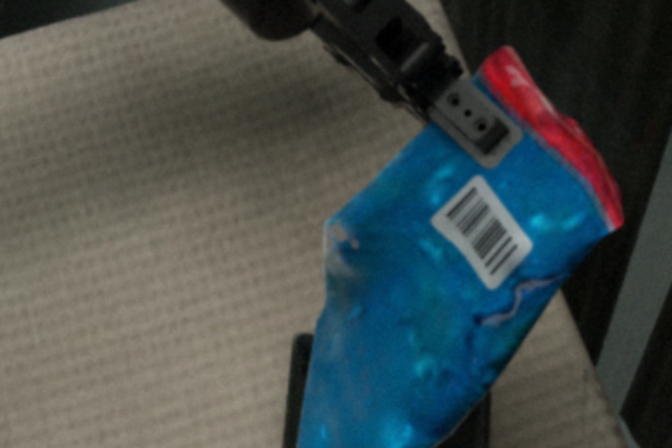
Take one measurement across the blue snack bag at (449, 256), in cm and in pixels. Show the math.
Real size ≈ 18.9 cm
Edge pixels: (297, 435), (569, 118)
Size in the image = √((569 − 297)² + (435 − 118)²) = 418 px
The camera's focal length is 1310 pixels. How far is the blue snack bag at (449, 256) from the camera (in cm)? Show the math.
Depth = focal length × real size / size in the image = 1310 × 18.9 / 418 = 59.2 cm
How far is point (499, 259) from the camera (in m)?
0.532
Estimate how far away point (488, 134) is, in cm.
54.5
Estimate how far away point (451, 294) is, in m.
0.546
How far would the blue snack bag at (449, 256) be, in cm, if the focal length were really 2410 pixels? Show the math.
Depth = focal length × real size / size in the image = 2410 × 18.9 / 418 = 109.0 cm
